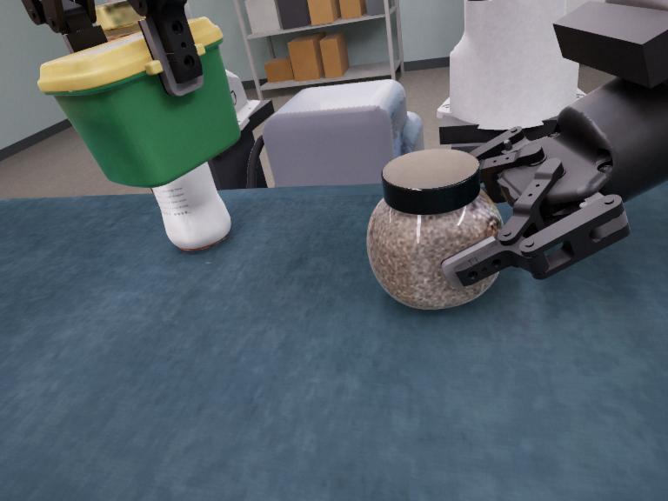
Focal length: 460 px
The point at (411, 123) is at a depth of 819 millimeters.
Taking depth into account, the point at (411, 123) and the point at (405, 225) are 574 millimeters apart.
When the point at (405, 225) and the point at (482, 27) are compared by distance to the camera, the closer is the point at (405, 225).
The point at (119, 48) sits 219 millimeters from the camera.
